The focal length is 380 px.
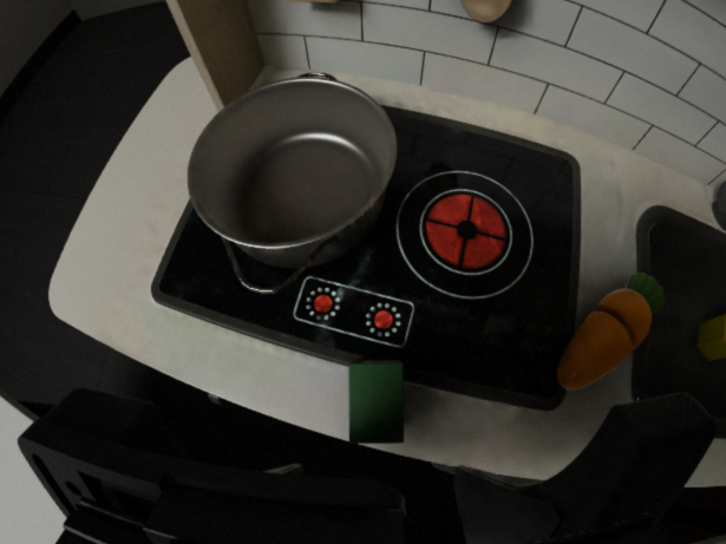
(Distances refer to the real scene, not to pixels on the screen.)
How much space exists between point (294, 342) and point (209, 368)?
0.058 m

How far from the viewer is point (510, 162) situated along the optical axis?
0.825 feet

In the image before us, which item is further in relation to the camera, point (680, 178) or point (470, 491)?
point (680, 178)

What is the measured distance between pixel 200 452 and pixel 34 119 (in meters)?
1.603

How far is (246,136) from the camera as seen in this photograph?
24.0 centimetres

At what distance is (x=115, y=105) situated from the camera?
1080mm

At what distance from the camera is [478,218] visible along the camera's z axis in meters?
0.237

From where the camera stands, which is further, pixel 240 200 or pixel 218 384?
pixel 240 200

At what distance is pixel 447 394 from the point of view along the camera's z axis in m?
0.205

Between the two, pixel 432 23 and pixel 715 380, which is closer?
pixel 432 23

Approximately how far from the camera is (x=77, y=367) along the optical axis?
0.767 metres

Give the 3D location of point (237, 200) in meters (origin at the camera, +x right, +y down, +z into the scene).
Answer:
(-0.087, -0.050, 0.248)

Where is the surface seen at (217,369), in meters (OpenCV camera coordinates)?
(-0.089, 0.060, 0.214)

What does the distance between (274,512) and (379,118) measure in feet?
0.686

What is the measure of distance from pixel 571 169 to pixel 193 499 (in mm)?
298

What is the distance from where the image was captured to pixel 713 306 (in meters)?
0.269

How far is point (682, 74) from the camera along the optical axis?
17.3 centimetres
